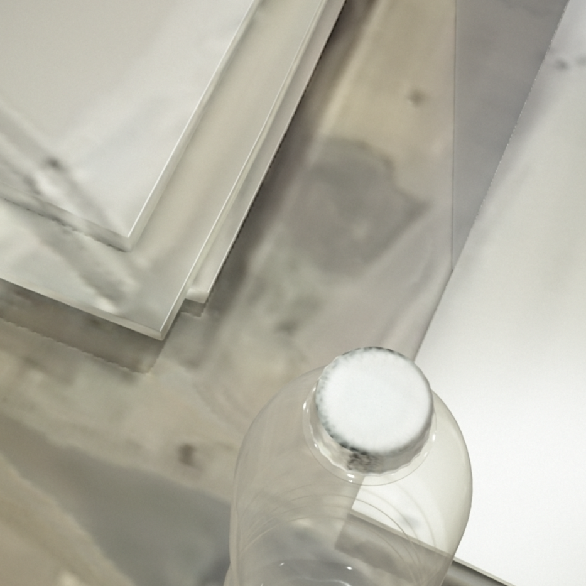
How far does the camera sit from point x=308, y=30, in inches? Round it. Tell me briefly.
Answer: Its depth is about 29 inches.
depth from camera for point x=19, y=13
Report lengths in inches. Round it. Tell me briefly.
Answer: Close to 29 inches.
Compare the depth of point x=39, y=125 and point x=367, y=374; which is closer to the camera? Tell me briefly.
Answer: Point x=367, y=374 is the nearer one.
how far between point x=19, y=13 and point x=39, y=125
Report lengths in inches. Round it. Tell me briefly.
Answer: Roughly 2 inches.
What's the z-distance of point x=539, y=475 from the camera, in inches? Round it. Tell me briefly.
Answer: I'd say 27 inches.
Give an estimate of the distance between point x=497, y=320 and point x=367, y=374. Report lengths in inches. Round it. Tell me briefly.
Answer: I'd say 9 inches.
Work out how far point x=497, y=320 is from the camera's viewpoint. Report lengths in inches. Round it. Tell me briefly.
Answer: Around 28 inches.
